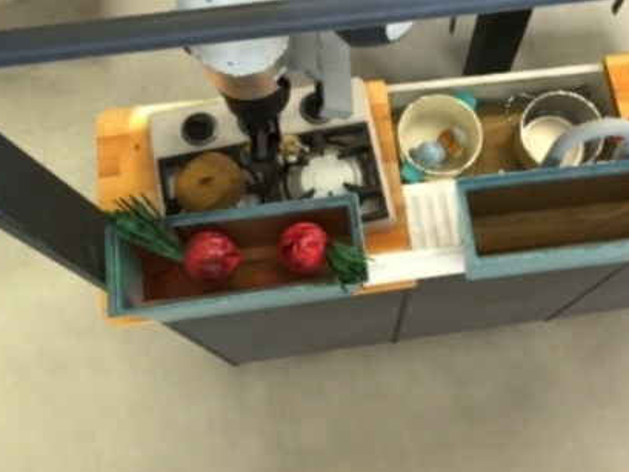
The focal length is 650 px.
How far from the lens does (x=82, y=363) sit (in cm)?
143.3

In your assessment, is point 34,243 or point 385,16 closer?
point 385,16

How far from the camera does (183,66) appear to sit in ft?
5.369

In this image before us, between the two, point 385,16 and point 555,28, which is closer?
point 385,16

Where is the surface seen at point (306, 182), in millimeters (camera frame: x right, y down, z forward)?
(-7, -70, 872)

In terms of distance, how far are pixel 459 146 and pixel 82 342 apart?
93.0cm

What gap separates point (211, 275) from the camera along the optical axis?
0.702 m

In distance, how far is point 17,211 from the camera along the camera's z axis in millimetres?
555

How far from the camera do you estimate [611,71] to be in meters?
0.910

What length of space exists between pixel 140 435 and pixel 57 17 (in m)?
1.027

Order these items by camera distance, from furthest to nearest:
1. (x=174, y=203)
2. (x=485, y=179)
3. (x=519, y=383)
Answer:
(x=519, y=383) → (x=174, y=203) → (x=485, y=179)

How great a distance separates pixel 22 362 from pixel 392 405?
0.777 metres

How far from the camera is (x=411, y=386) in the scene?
1.358 metres

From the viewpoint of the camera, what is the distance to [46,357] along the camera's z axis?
144.3cm

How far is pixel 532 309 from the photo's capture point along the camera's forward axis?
1209 mm

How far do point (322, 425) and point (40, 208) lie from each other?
89.7 centimetres

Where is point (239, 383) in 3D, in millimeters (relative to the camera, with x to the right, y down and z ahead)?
(-153, 310, 1392)
